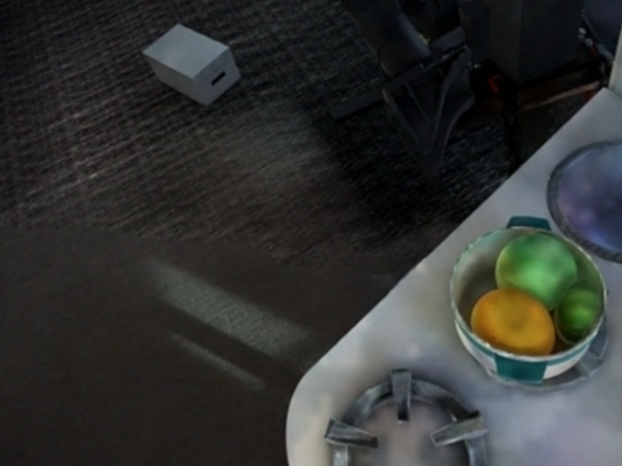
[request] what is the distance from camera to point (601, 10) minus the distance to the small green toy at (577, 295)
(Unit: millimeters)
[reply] 803 mm.
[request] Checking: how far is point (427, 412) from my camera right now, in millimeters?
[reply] 517 mm.
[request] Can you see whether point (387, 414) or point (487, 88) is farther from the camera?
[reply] Point (487, 88).
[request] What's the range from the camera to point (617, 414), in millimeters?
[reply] 478 mm.
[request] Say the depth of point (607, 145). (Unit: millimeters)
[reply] 625 mm.
